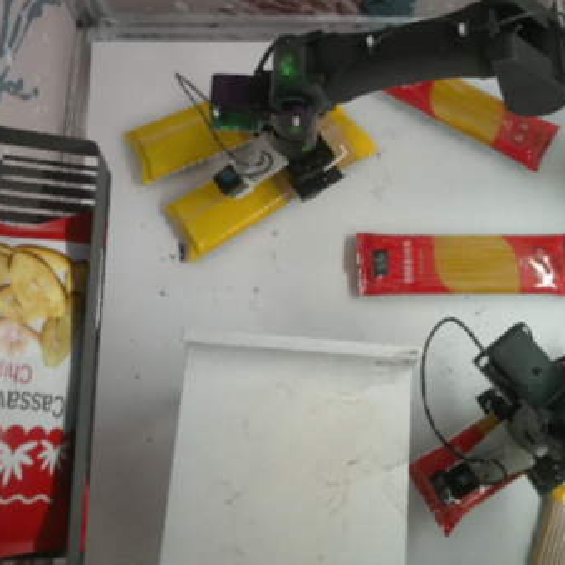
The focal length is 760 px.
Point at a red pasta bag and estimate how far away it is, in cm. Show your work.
Position in the image: (406, 271)
Edges: (465, 234), (465, 294)
Size in pixels = 294 - 234 = 60 px
Real size ~ 8.1 cm
Distance from the camera = focal length * real size / size in pixels = 760 * 8.1 / 60 = 102.6 cm
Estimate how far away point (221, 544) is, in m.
0.609
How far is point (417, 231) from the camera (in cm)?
105.8
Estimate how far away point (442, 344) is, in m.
1.007
